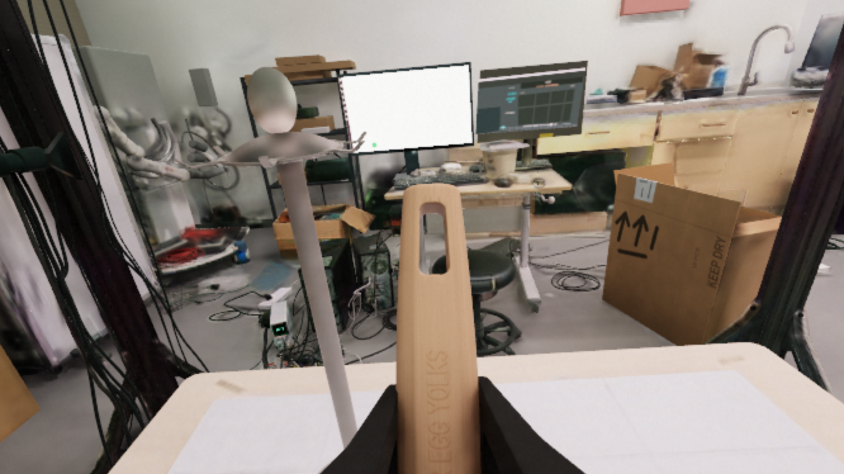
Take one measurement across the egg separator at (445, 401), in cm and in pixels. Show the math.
True size ≈ 2.2 cm
Opposite edges: (398, 403), (478, 401)
Size in pixels = √((478 - 398)² + (403 - 401)²) = 80 px
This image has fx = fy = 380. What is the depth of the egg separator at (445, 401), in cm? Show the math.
Distance = focal length × true size / size in pixels = 380 × 2.2 / 80 = 10.5 cm
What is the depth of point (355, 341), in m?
1.749
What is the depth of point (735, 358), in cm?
60.2
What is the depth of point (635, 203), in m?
1.582
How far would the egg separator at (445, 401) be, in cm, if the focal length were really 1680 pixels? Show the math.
Distance = focal length × true size / size in pixels = 1680 × 2.2 / 80 = 46.2 cm
